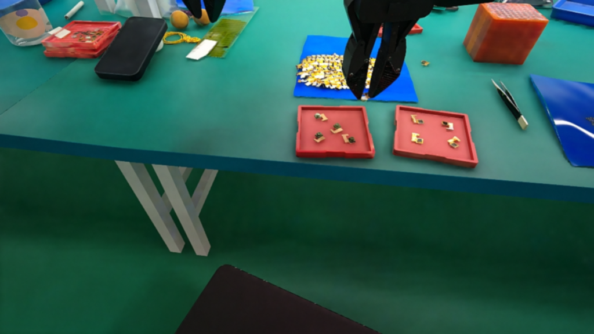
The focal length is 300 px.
Between point (14, 66) and the black tweezers at (509, 102), the one that comes first in depth is the black tweezers at (509, 102).
The distance from the camera to the white paper slip at (195, 53) is 58.0 cm.
The z-distance from the camera to the green film strip at (227, 30) is 66.2 cm.
Looking through the camera, the tray at (65, 39) is about 56.0 cm away.
The camera sees point (90, 214) at a depth of 122.8 cm.
Between point (235, 88) and point (76, 265), the more distant from the lens is point (76, 265).
